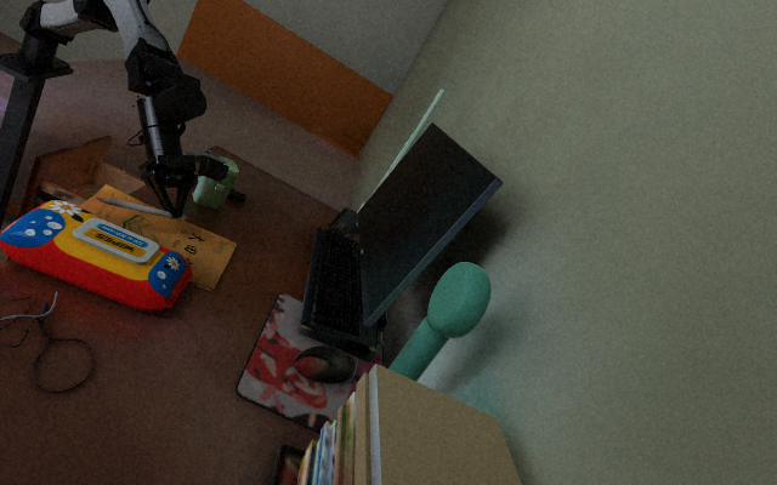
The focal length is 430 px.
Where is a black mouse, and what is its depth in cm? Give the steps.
Pixel: (317, 365)
Edges: (321, 382), (328, 347)
Apparent size = sqrt((328 - 321)**2 + (382 - 347)**2) = 36 px
Actual size ~ 5.6 cm
Depth = focal length * actual size / apparent size = 430 * 5.6 / 36 = 66.9 cm
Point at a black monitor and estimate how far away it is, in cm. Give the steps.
Pixel: (396, 224)
Edges: (361, 282), (467, 151)
Apparent size = sqrt((467 - 361)**2 + (282 - 151)**2) = 169 px
Actual size ~ 31.7 cm
Depth = focal length * actual size / apparent size = 430 * 31.7 / 169 = 80.7 cm
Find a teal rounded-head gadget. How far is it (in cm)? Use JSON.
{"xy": [460, 308], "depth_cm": 50.9}
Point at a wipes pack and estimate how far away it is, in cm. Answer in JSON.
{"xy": [73, 244], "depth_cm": 55.3}
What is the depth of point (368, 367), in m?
0.765
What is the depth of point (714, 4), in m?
0.540
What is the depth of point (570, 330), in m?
0.495
